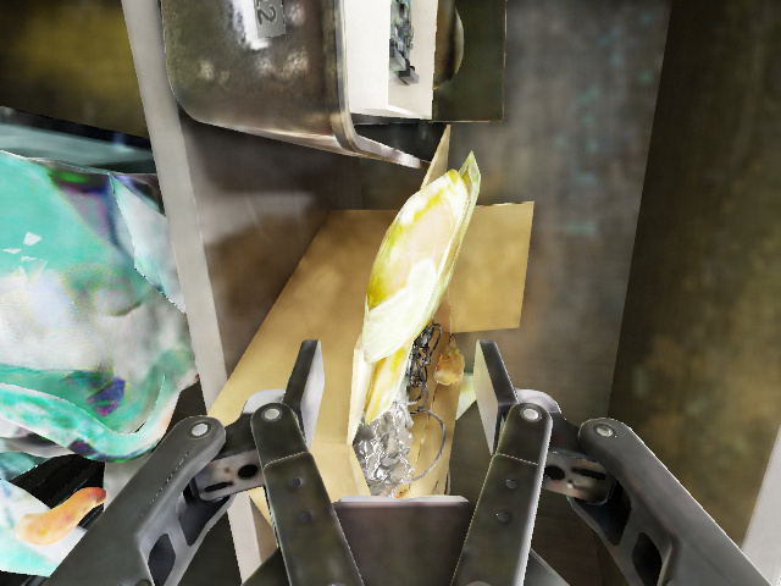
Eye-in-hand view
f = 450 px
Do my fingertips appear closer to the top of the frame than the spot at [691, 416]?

yes

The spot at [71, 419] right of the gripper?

no

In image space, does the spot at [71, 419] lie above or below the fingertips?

below

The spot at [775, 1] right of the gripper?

yes

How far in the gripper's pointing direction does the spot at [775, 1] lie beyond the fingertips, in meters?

approx. 0.194m

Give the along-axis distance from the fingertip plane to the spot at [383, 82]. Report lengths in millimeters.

approx. 118mm

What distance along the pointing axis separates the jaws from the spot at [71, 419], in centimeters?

approx. 11.8cm

